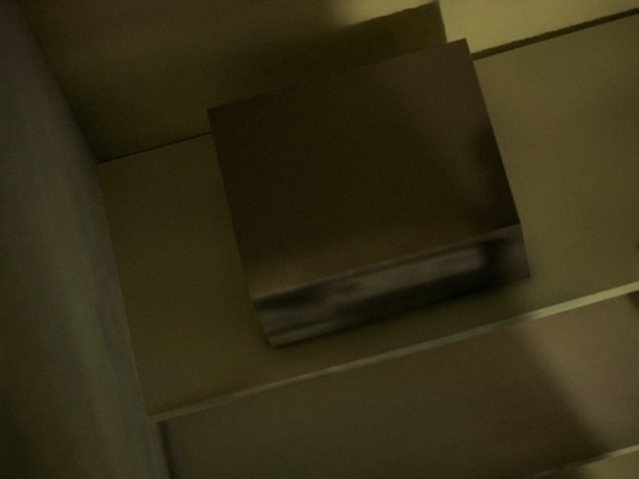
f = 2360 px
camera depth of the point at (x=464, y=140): 2.22 m.
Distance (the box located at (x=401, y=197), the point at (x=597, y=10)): 0.33 m.
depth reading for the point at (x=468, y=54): 2.27 m.
